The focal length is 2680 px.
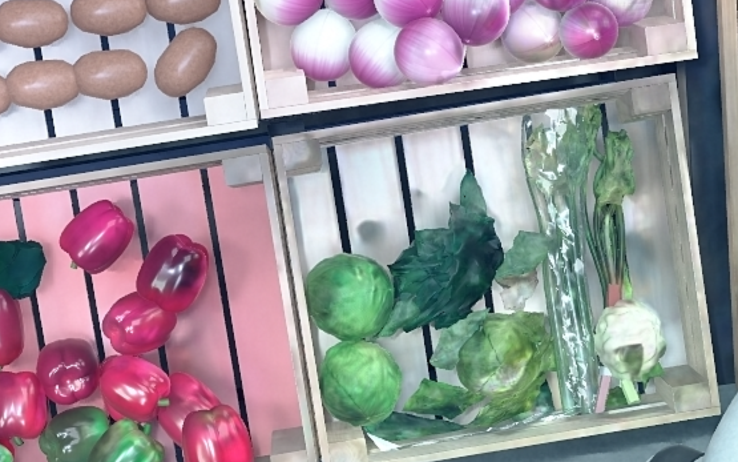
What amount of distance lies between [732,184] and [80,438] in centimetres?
74.6

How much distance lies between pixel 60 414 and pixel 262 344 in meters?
0.238

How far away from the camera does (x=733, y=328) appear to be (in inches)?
115.70

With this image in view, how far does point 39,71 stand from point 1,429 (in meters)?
0.423

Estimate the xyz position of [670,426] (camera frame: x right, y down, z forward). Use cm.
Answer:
(38.0, 24.6, 338.0)

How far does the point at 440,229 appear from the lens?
2.901m

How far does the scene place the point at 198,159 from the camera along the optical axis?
279.1cm

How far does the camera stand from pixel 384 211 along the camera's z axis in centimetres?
295.3

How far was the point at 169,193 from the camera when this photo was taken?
2939 millimetres

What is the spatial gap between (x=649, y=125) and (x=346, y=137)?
350 mm

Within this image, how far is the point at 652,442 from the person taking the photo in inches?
132.84

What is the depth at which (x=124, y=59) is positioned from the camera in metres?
2.706

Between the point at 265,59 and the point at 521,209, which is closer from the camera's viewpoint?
the point at 265,59

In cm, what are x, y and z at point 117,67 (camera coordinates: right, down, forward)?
(-25.3, -16.5, 270.1)

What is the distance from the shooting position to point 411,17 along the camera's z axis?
264.2 cm

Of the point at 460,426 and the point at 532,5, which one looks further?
the point at 460,426

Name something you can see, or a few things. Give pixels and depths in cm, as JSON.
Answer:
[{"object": "green cabbage", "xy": [362, 294], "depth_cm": 287.0}, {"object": "dark green leafy vegetable", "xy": [426, 274], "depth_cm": 289.7}, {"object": "lettuce", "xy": [474, 342], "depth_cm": 287.2}, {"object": "round purple white vegetable", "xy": [480, 5], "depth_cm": 262.4}]
